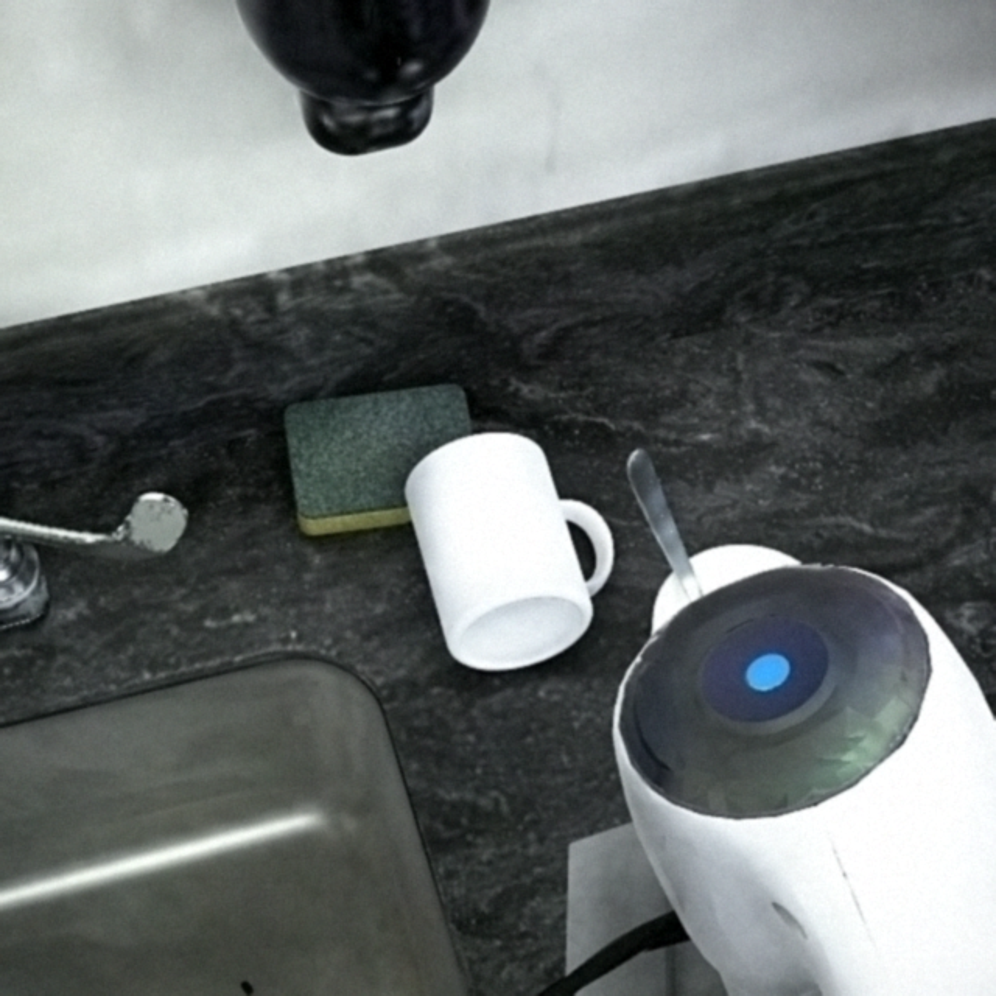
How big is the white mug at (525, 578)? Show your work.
True span ≈ 10.7 cm
Endpoints: (485, 434), (548, 658)
Span in the image = √((548 − 485)² + (658 − 434)²) = 233 px
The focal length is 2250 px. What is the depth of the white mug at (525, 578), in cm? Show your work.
Depth = focal length × true span / span in the image = 2250 × 10.7 / 233 = 103.3 cm
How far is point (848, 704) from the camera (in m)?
0.465
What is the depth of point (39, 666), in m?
1.032
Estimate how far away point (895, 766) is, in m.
0.457
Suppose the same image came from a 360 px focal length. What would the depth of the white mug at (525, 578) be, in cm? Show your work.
Depth = focal length × true span / span in the image = 360 × 10.7 / 233 = 16.5 cm
